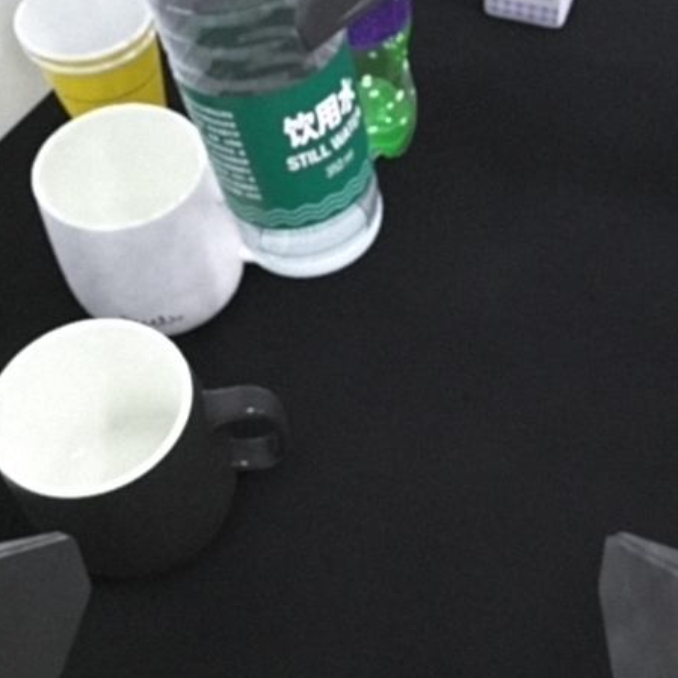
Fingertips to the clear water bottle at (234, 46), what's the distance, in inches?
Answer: The clear water bottle at (234, 46) lies roughly 7.6 inches from the fingertips.
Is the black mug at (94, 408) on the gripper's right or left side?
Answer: The side of the gripper that the black mug at (94, 408) is on is the left.
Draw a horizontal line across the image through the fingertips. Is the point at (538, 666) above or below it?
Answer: In the image, the point at (538, 666) is below the fingertips.
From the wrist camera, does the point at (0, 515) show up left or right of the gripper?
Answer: Measured against the claw, the point at (0, 515) lies left.
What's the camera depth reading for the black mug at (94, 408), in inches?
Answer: The range from the camera to the black mug at (94, 408) is 18.1 inches.
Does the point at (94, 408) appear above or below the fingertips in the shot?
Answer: The point at (94, 408) appears above the fingertips in the shot.
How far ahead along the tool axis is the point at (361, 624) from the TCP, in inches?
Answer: The remaining forward travel before the fingers are even with the point at (361, 624) is 7.0 inches.
